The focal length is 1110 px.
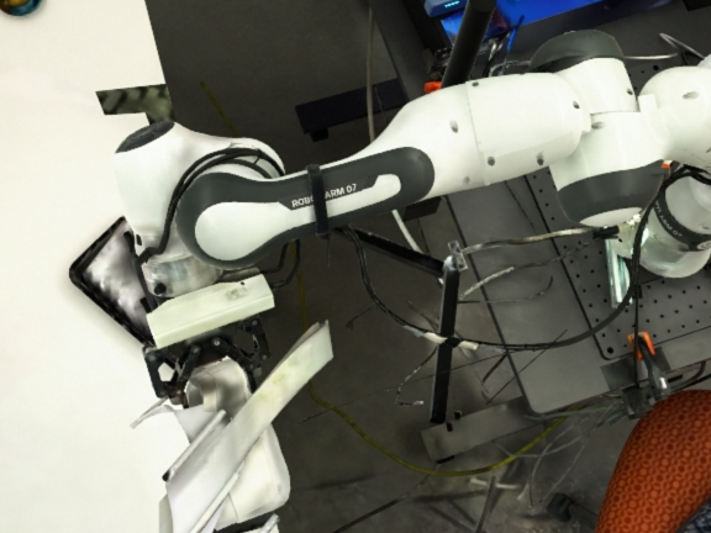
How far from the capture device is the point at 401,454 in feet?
7.78

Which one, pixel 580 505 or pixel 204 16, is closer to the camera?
pixel 580 505

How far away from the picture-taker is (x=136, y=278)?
5.344 ft

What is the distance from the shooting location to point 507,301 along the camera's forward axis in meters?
1.71

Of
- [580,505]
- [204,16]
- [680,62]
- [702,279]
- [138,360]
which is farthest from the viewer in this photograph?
[204,16]

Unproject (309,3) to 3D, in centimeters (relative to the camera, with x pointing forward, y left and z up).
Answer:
(275.0, 11.4, 65.1)

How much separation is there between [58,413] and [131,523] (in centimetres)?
18.6

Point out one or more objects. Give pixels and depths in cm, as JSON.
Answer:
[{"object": "white headset", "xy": [243, 468], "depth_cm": 126.8}]

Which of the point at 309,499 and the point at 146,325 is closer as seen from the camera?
the point at 146,325

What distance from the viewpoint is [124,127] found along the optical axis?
1.72 metres

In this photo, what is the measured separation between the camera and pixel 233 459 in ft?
4.14

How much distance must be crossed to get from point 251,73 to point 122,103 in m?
0.97

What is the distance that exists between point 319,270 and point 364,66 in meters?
0.55

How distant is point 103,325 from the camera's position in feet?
5.25

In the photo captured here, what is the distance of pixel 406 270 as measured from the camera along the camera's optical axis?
2.52 meters

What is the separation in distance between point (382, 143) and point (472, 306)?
1.44m

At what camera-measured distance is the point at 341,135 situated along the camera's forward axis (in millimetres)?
2629

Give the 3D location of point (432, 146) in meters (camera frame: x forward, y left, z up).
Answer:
(1.108, -0.077, 0.120)
